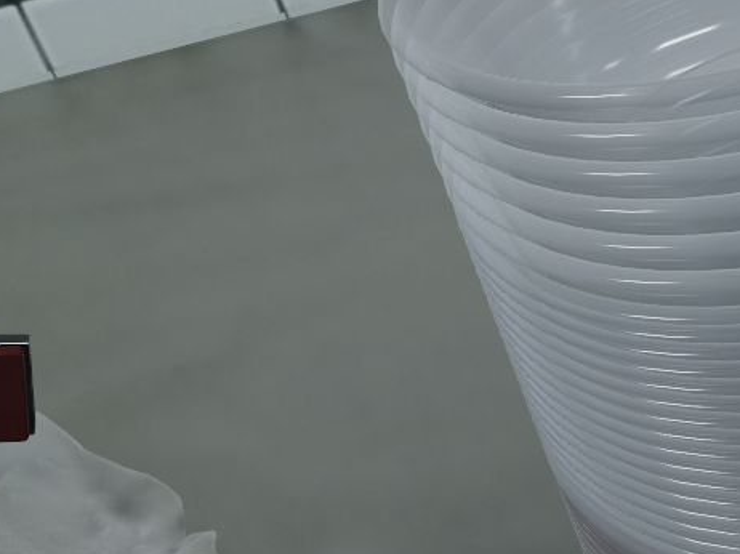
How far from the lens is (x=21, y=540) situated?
47.0 centimetres

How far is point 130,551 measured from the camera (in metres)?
0.50

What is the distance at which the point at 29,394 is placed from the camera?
1.149ft

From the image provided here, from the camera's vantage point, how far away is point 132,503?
1.674ft

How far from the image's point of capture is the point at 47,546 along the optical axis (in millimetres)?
480

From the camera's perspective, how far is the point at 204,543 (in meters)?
0.50

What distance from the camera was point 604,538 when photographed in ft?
0.85
